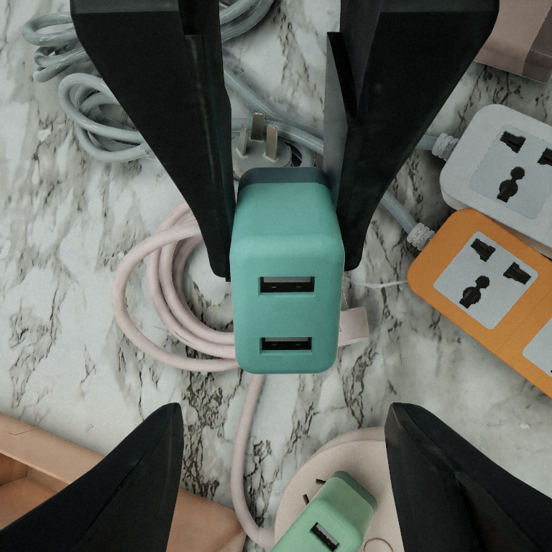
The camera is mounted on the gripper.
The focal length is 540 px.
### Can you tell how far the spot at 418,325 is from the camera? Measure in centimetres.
It's about 29.4 centimetres away.

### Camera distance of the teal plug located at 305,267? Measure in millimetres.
Depth: 123 millimetres.

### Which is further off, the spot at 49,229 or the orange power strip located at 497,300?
That's the spot at 49,229.

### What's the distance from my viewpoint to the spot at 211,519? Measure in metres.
0.306 metres.

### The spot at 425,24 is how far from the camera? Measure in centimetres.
It's roughly 10.3 centimetres from the lens.

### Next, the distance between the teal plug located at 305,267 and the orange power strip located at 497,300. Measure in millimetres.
About 162 millimetres apart.

